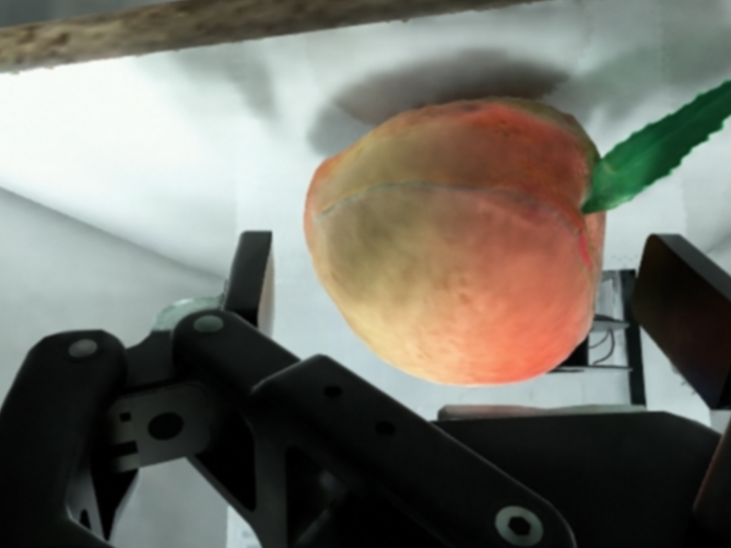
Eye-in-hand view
Q: Do you think the peach at <405, 253> or pixel <456, 537> is closer to the camera? Answer in JSON.
A: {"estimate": "pixel <456, 537>"}
Q: Okay, pixel <488, 76> versus pixel <42, 370>: which one's closer to the camera? Answer in JSON.
A: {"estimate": "pixel <42, 370>"}
Q: Measure the peach at <405, 253> to pixel <537, 206>, straight line. Report lengths in millimetres. Answer in JSON.
A: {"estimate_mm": 29}
